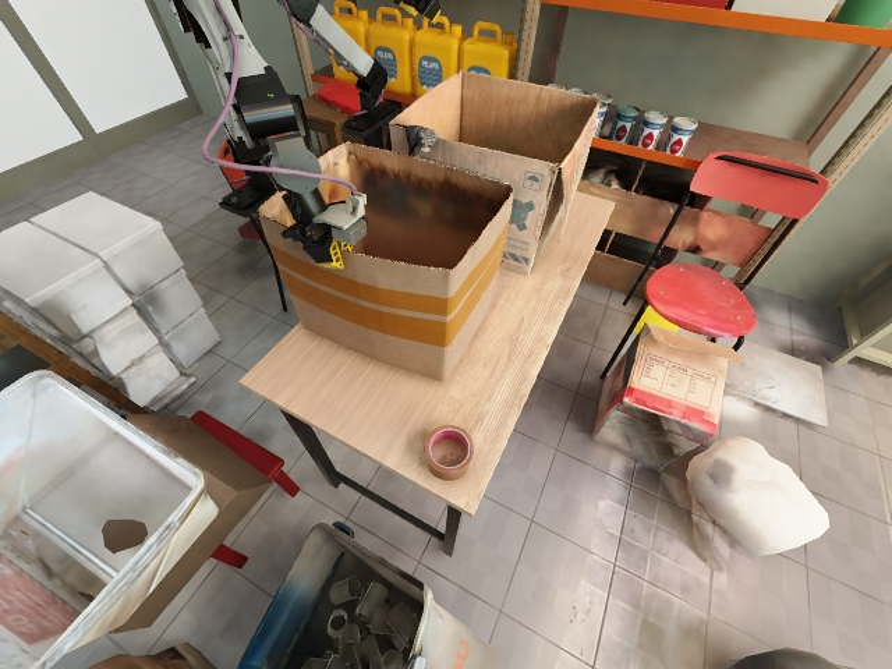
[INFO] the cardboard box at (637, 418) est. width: 0.4 m
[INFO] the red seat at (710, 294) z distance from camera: 1.5 m
